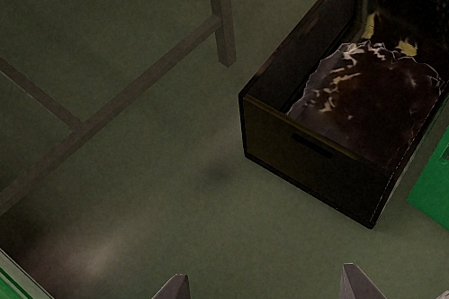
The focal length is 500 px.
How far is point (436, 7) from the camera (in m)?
1.36
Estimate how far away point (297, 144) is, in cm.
113.2
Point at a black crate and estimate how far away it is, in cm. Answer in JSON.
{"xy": [320, 167], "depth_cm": 115.5}
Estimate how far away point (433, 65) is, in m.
1.51
